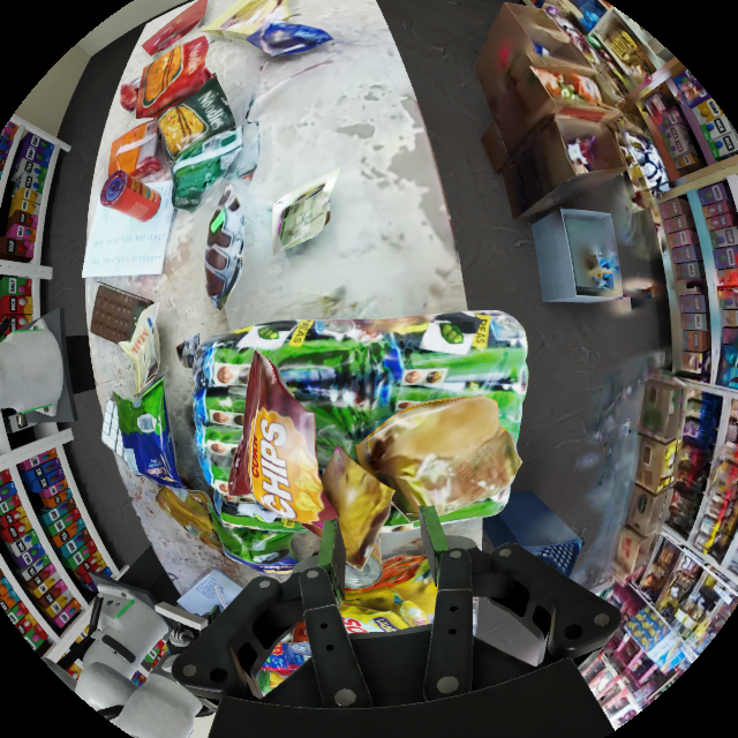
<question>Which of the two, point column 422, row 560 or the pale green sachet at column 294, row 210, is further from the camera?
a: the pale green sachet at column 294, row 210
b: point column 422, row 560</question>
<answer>b: point column 422, row 560</answer>
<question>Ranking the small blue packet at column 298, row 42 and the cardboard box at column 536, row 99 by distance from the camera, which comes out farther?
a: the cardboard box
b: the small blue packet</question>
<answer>a: the cardboard box</answer>
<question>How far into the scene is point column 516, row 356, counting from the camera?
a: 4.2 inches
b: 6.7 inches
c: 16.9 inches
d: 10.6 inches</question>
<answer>d: 10.6 inches</answer>
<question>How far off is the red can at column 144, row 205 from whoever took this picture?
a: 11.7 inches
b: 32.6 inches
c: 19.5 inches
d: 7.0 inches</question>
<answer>a: 11.7 inches</answer>
